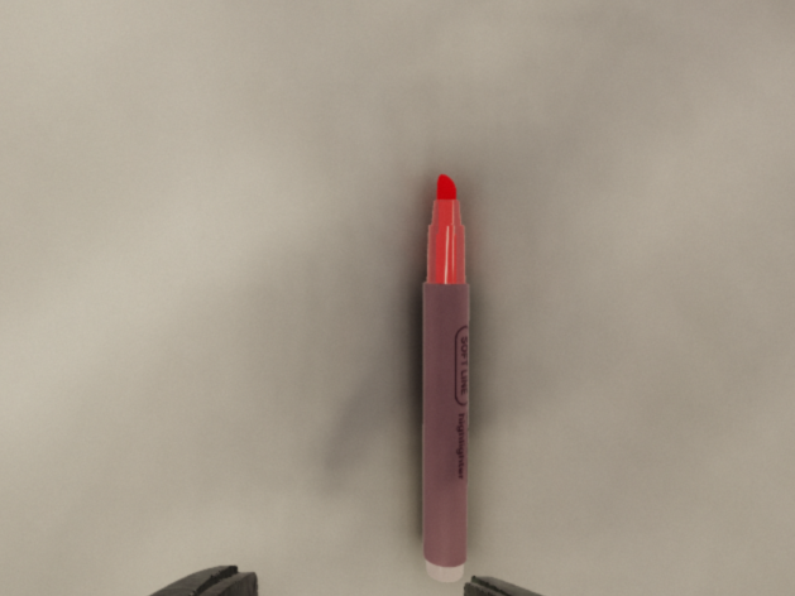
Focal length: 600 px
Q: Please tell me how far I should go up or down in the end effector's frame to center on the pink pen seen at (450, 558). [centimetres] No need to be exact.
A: The up/down offset of the pink pen seen at (450, 558) from the tool axis, in the gripper frame, is 3cm down.
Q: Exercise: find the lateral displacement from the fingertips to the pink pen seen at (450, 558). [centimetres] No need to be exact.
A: 3cm right to line up with the pink pen seen at (450, 558).
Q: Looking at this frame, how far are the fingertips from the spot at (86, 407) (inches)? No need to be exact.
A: roughly 3in
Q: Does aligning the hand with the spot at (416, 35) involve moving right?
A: yep
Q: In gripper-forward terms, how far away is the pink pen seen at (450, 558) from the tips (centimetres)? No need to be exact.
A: Close to 3cm.
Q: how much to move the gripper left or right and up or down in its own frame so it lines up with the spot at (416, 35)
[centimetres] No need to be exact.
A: To line the gripper up with the spot at (416, 35) in its own frame, it should move 2cm right and 9cm up.
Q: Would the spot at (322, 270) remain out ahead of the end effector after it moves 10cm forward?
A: nope
